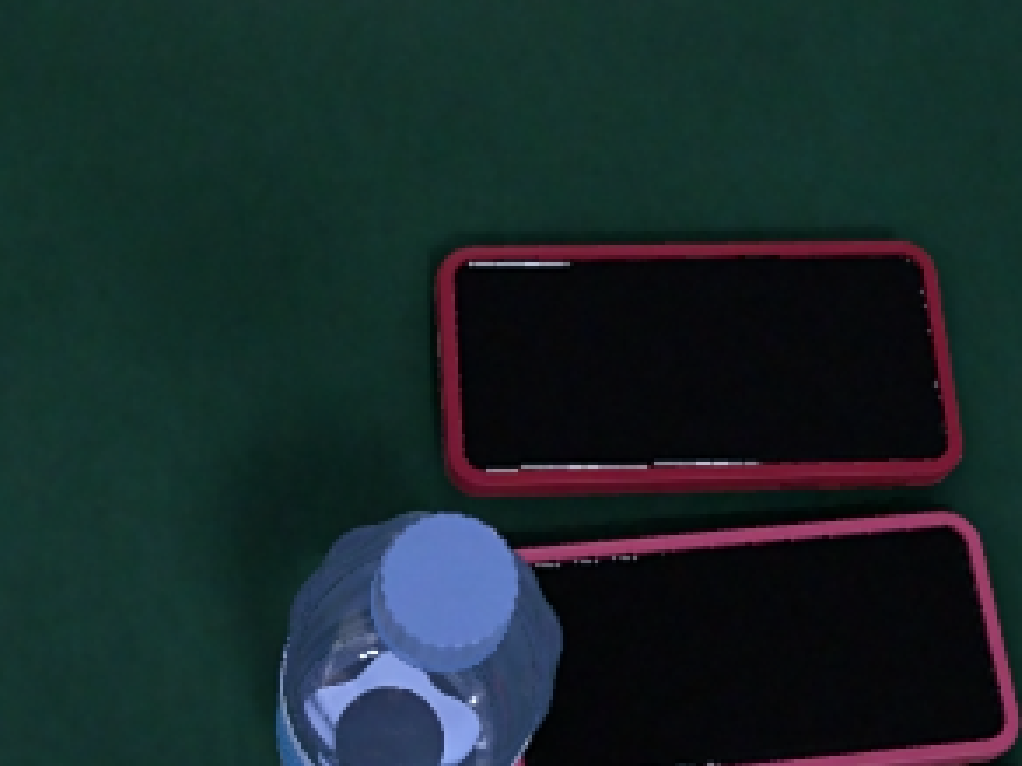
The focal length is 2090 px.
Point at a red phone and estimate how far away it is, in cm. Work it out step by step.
Pixel: (726, 383)
Endpoints: (441, 373), (948, 360)
Size in the image = sqrt((948 - 441)^2 + (373 - 360)^2) = 507 px
Real size: about 16.7 cm
Depth = focal length * real size / size in the image = 2090 * 16.7 / 507 = 68.8 cm
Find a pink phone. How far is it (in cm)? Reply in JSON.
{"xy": [754, 690], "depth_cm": 63.7}
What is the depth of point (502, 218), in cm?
70.8
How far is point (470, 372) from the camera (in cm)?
67.0
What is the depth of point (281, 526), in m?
0.659
